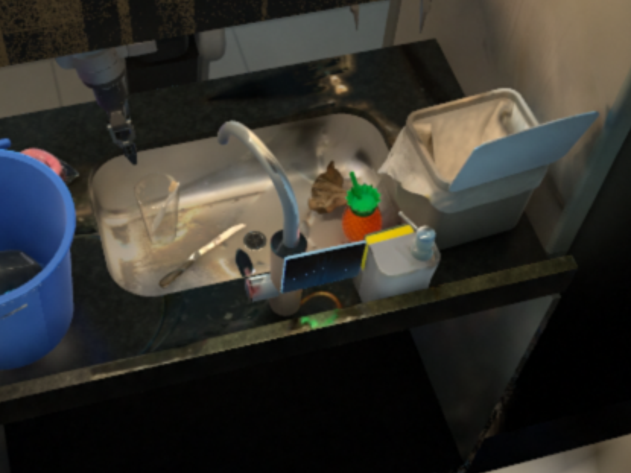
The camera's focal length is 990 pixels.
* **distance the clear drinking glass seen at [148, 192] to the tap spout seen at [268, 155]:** 0.49m
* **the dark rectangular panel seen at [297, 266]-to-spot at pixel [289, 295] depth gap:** 0.21m
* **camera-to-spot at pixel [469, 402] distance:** 2.24m
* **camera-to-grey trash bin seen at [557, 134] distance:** 1.48m
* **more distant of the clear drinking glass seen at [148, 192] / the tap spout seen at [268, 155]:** The clear drinking glass
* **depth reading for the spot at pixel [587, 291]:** 1.94m
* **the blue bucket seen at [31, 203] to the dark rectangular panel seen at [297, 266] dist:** 0.46m
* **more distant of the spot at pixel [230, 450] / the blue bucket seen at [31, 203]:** The spot at pixel [230, 450]
